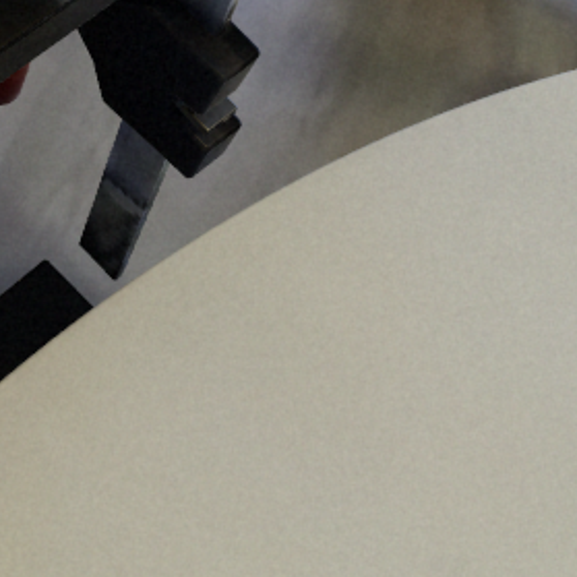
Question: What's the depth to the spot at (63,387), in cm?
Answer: Estimated at 41.8 cm.

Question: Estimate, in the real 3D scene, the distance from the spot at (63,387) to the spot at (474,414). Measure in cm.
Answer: Close to 12.8 cm.

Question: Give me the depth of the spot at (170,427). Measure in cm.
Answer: Somewhere near 42.3 cm.

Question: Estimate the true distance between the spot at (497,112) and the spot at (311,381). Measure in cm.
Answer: Somewhere around 12.4 cm.

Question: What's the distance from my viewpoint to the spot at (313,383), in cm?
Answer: Approximately 44.2 cm.

